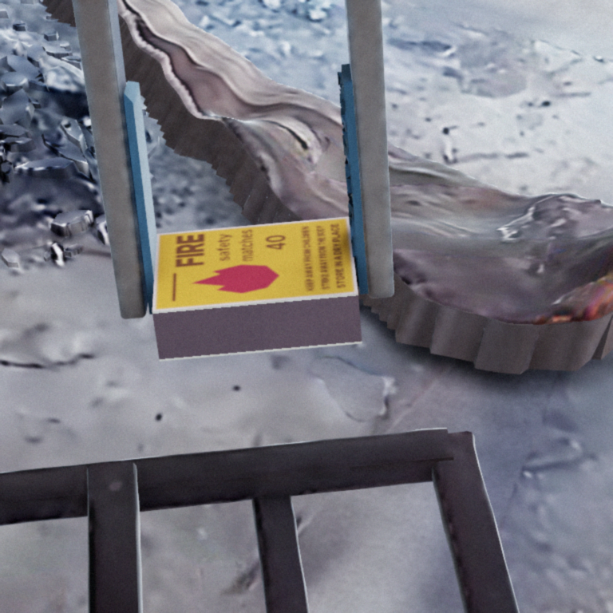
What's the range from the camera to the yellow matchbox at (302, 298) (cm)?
42.8
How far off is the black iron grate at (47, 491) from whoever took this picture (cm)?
46.3
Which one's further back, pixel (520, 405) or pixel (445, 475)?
pixel (520, 405)
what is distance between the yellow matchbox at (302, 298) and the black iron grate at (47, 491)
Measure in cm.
8.7
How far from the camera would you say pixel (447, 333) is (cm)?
70.5
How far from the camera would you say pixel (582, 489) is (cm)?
66.2
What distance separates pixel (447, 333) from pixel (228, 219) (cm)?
13.9
